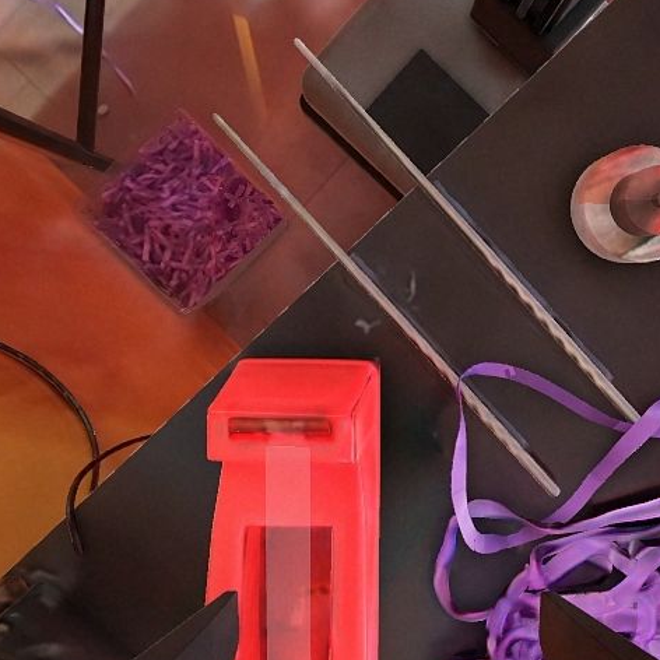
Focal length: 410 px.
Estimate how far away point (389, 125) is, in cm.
70.8
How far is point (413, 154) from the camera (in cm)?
71.2
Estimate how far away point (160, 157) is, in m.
0.799
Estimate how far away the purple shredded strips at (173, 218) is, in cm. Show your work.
Actual size ~ 27.6 cm
Edge pixels: (132, 260), (232, 160)
Apparent size = sqrt((232 - 132)**2 + (260 - 160)**2) = 141 px
Distance from the camera = focal length * actual size / apparent size = 410 * 27.6 / 141 = 80.3 cm
